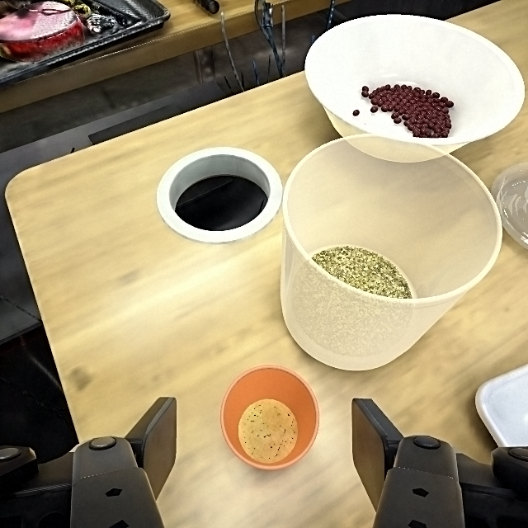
State the lateral offset of the translucent container near (450,253) with respect to the gripper tips.

93 mm to the right

How much should the end effector move right or left, up or down, and forward or back to get to the orange cup near (261,380)?

2 mm to the left, 4 mm up, 46 mm forward

If we only count the gripper's forward direction, how far is point (497,78) from the fingertips?

approx. 153 mm

find the forward offset of the yellow-green granules near (368,280) from the fingertips along the approach axis

approx. 98 mm

